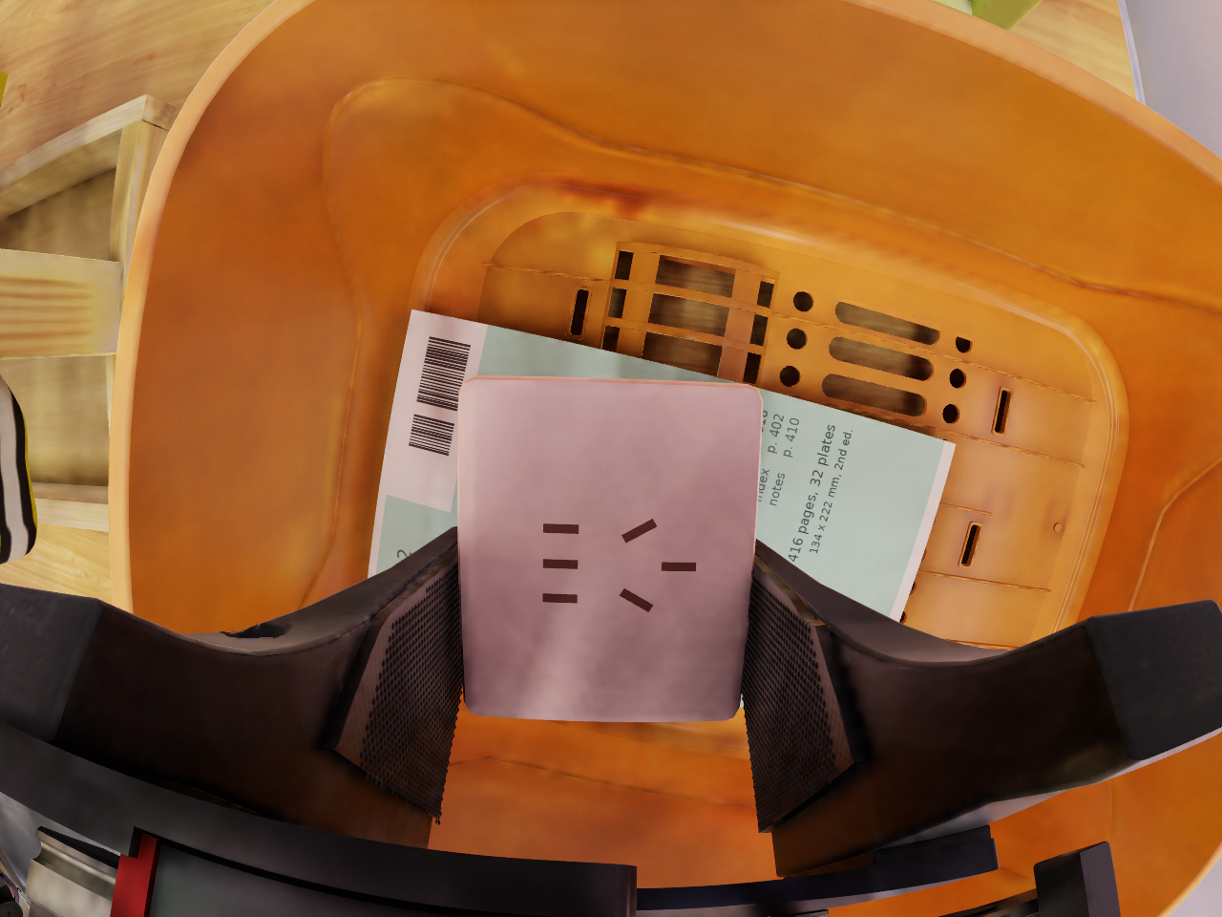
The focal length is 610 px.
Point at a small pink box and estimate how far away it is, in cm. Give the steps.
Position in the image: (563, 501)
Endpoints: (458, 545), (754, 554)
Apparent span = sqrt((754 - 458)^2 + (554 - 545)^2) = 296 px
True span ≈ 5.8 cm
Distance = focal length * true span / apparent span = 610 * 5.8 / 296 = 12.0 cm
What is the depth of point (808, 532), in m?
0.230
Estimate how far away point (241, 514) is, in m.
0.168
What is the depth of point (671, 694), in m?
0.120
